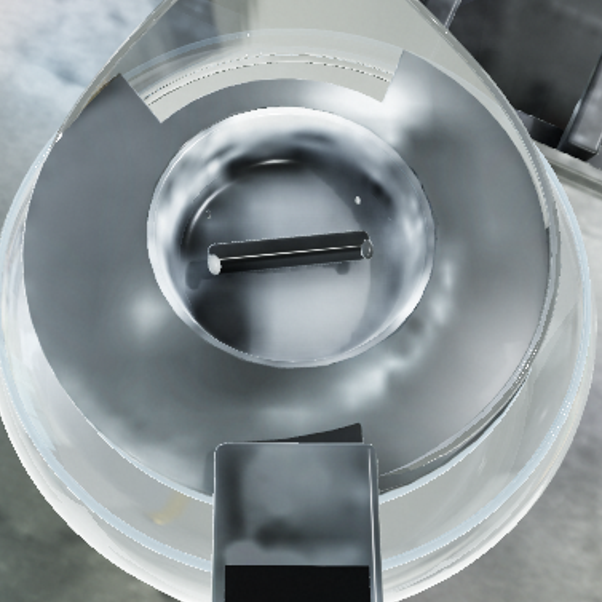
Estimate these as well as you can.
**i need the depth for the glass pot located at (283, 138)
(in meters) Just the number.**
0.163

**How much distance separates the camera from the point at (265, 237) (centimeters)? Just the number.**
16.1

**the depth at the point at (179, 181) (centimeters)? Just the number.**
15.5

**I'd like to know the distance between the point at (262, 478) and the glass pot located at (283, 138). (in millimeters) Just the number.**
67

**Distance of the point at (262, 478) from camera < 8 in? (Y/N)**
Y.

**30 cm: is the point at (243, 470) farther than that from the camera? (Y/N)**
N.

